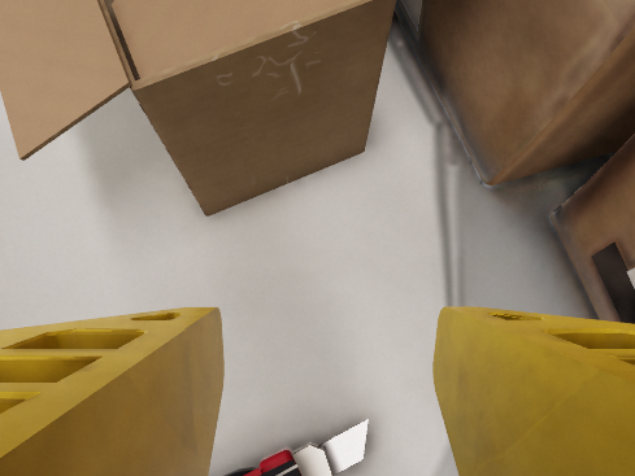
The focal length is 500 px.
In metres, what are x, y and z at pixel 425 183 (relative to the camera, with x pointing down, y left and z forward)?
(-0.035, -0.068, 0.320)

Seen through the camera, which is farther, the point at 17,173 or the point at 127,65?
the point at 17,173

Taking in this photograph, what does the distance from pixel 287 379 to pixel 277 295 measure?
0.05 metres

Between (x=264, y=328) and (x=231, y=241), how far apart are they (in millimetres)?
58

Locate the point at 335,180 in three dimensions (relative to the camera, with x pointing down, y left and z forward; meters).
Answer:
(-0.037, -0.011, 0.320)

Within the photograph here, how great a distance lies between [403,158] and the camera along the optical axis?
325 mm

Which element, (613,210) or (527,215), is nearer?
(613,210)

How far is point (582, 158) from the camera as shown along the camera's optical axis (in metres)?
0.32

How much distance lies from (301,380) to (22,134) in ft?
0.61

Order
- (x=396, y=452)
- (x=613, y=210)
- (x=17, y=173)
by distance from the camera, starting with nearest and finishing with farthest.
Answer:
(x=613, y=210)
(x=396, y=452)
(x=17, y=173)

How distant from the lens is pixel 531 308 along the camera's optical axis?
0.973 ft

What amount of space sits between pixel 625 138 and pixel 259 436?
0.27 metres

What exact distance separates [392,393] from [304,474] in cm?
6.4

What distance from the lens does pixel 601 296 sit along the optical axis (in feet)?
0.92

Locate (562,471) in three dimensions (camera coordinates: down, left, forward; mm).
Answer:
(21, -22, 47)

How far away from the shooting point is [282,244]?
1.006ft

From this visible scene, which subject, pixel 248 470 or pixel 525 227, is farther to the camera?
pixel 525 227

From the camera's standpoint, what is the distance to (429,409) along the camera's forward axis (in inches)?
10.97

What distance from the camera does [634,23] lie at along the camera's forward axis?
173 millimetres

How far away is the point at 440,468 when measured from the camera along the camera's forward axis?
27.0 centimetres

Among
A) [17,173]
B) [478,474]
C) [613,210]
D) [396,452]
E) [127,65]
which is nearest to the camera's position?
[478,474]

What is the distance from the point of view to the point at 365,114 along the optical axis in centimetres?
27.8

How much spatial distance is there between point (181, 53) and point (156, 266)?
0.500 feet
